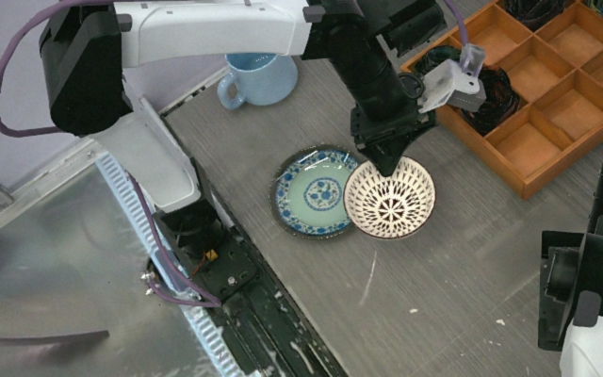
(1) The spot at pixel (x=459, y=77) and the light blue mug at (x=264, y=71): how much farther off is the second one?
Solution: About 26.4 centimetres
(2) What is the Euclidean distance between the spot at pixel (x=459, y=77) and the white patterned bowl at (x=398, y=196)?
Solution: About 19.3 centimetres
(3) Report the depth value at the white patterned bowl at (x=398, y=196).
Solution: About 84.8 centimetres
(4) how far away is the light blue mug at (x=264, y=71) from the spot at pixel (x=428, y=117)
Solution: About 32.8 centimetres
